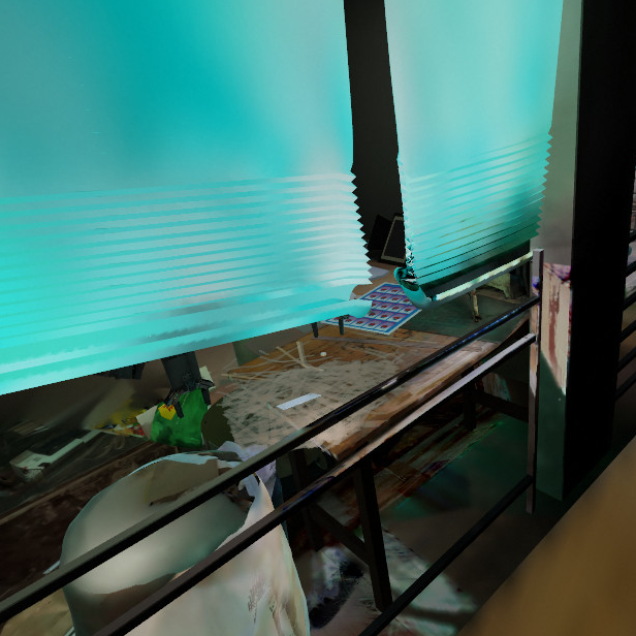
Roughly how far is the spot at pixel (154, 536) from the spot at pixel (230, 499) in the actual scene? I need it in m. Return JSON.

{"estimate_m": 0.175}

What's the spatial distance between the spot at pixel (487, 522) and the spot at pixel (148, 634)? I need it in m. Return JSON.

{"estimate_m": 1.149}

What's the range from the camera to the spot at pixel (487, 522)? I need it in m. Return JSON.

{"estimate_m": 1.674}

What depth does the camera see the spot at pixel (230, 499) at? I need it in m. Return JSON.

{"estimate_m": 1.144}

